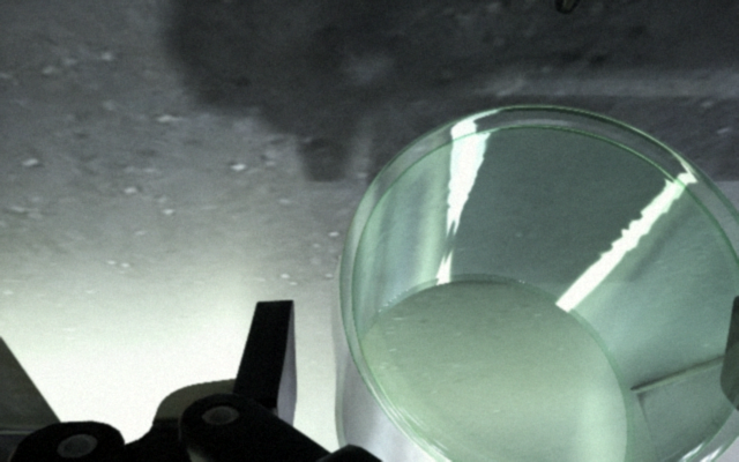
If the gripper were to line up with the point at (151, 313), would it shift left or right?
Left.
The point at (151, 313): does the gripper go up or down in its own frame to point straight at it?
Down.
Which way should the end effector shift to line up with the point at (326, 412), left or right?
Left.
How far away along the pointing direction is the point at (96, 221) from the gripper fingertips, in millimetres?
Approx. 38mm.
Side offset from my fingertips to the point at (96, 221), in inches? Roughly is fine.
4in left.
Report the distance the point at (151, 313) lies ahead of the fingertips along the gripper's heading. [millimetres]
Approx. 84mm.
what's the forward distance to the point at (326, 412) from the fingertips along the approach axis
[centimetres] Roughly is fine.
Approx. 18cm.
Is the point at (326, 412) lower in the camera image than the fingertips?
Yes.
